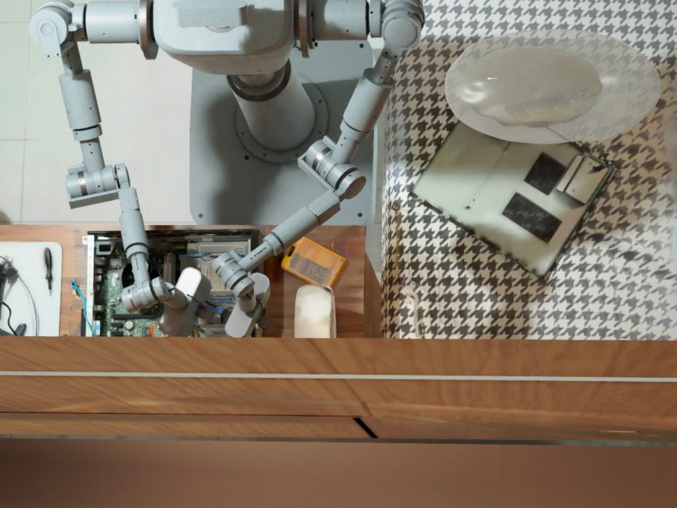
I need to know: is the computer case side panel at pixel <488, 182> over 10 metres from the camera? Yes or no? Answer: no
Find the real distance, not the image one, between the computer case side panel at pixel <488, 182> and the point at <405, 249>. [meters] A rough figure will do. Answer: about 0.3 metres
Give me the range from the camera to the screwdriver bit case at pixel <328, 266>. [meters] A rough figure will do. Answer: about 4.5 metres
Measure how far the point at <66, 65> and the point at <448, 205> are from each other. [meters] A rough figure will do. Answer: about 1.0 metres
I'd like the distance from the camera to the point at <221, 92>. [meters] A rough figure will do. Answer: about 5.1 metres
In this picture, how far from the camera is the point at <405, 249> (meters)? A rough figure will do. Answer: about 4.7 metres
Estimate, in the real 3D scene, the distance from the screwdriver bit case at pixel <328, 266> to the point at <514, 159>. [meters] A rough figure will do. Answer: about 0.6 metres
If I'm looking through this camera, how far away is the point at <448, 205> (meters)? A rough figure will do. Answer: about 4.7 metres
